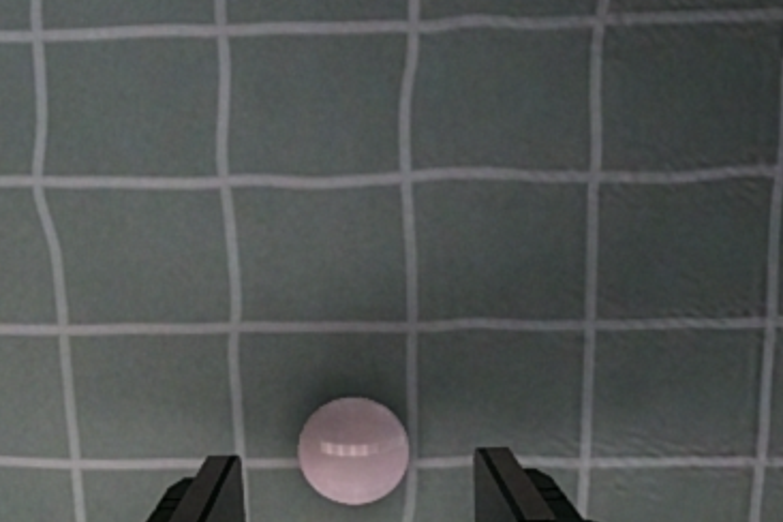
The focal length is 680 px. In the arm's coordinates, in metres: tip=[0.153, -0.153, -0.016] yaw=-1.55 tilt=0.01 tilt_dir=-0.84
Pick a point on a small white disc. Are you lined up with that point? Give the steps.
Small white disc: pixel (334, 441)
Going straight down, the gripper lands at: (355, 453)
Gap right in the picture ≈ -0.005 m
Gap up in the picture ≈ 0.003 m
Picture right, in the arm's axes = (cos(yaw), sin(yaw)) = (cos(-1.55), sin(-1.55)) = (0.021, -1.000)
Picture up, in the arm's axes = (-sin(yaw), cos(yaw)) = (1.000, 0.021)
Move = gap right · picture right + gap up · picture up = -0.005 · (0.021, -1.000) + 0.003 · (1.000, 0.021) = (0.003, 0.005) m
New position = tip + move = (0.153, -0.153) + (0.003, 0.005) = (0.156, -0.148) m
Distance to move = √(0.003² + 0.005²) = 0.006 m
Lined up (within 0.02 m)? 0.006 < 0.02, so yes
